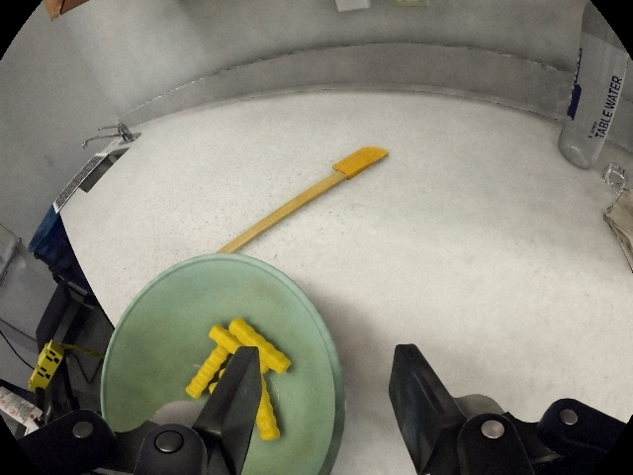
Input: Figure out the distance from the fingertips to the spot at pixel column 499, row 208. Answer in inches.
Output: Around 9.8 inches
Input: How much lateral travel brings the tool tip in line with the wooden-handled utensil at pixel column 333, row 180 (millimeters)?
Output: Right: 17 millimeters
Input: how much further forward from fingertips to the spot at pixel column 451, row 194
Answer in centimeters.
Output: Around 17.5 centimeters
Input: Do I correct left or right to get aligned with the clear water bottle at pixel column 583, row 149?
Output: Right
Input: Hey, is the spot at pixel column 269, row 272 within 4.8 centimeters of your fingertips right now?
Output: No
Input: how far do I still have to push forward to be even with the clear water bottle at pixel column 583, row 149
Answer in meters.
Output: Around 0.125 meters
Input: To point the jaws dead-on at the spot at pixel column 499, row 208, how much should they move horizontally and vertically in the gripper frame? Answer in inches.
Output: Right: 7.5 inches, up: 2.4 inches
